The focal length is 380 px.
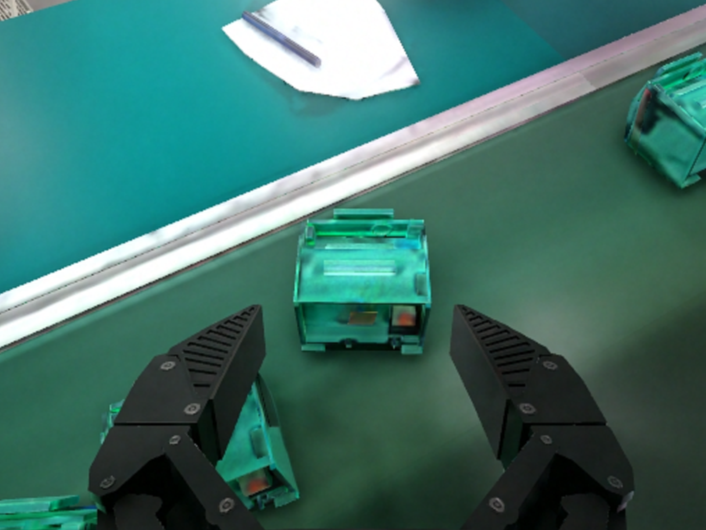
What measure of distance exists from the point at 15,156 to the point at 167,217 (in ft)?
0.466

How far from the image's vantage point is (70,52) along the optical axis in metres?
0.343

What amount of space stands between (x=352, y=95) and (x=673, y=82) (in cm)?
23.8

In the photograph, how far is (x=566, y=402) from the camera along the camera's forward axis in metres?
0.114

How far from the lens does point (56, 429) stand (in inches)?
8.60

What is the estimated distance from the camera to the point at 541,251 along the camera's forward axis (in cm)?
25.8

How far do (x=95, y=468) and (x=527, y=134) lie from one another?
1.078ft

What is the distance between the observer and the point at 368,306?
8.10 inches

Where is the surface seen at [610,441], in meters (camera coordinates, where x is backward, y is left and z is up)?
(-0.100, -0.069, -0.047)

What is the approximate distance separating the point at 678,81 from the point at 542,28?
0.409ft

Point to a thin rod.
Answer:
(292, 47)

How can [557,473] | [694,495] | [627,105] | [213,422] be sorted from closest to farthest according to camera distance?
[557,473], [213,422], [694,495], [627,105]

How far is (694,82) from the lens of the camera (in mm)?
273

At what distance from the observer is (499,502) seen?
0.083 meters

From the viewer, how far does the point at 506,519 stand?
7.9 centimetres

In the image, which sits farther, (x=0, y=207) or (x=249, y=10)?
(x=249, y=10)

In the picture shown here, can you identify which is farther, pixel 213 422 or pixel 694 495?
pixel 694 495

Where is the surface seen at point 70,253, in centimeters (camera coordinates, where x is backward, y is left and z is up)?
(-25.8, 19.3, 0.8)
